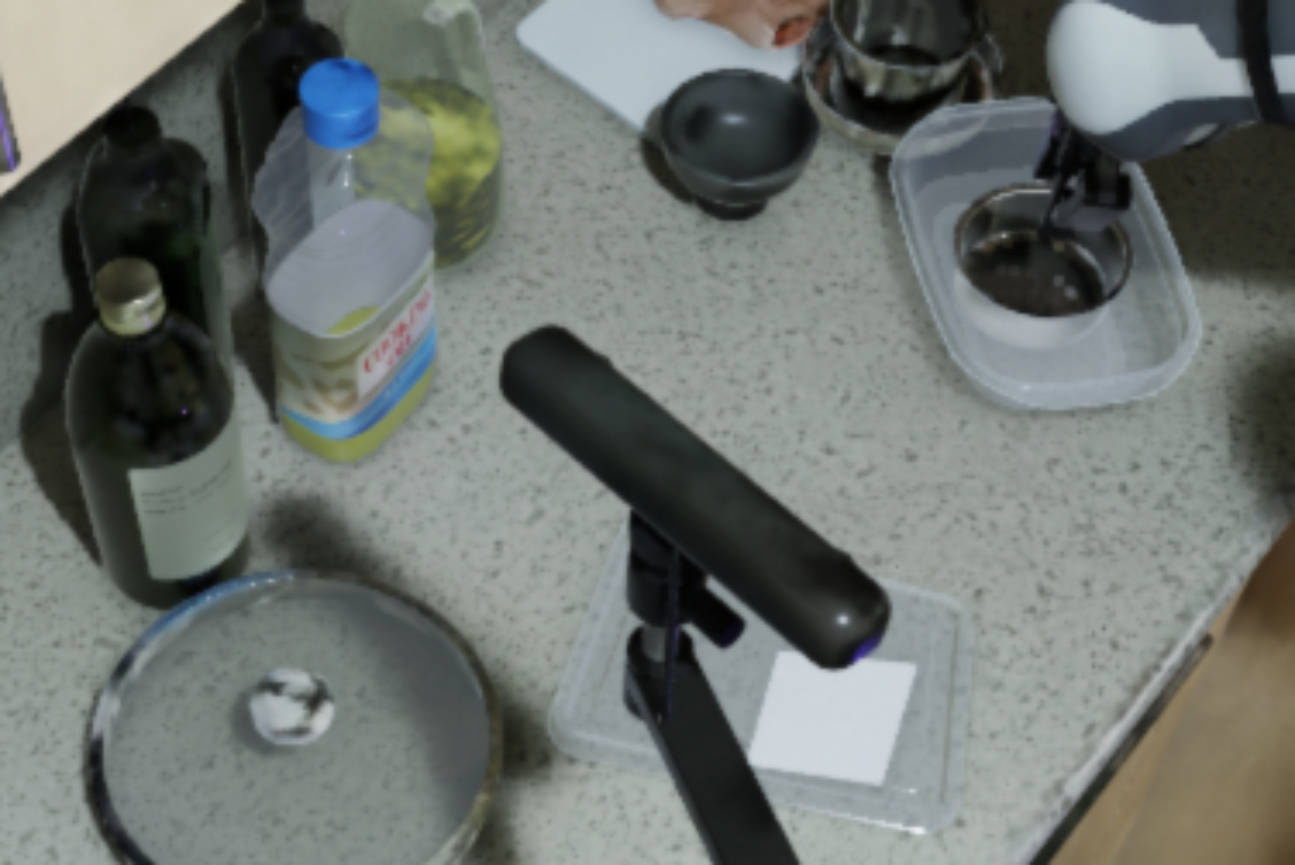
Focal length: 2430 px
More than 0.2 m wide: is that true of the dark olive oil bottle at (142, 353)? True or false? false
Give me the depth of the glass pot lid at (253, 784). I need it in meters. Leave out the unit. 1.30
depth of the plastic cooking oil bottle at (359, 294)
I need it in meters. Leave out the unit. 1.34
